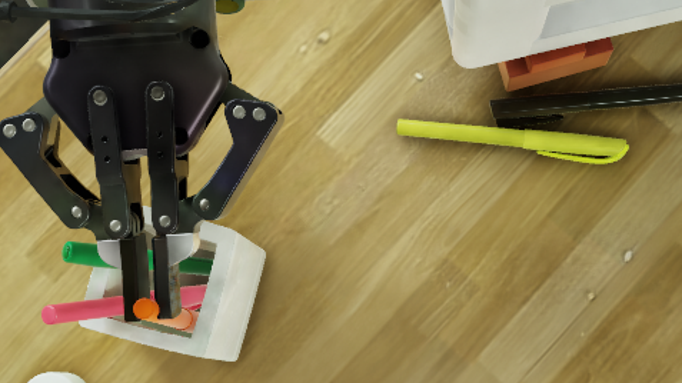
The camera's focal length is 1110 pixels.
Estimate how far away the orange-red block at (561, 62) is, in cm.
64.3
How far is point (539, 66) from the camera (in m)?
0.631
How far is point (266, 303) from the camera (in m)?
0.661
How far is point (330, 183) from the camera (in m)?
0.671
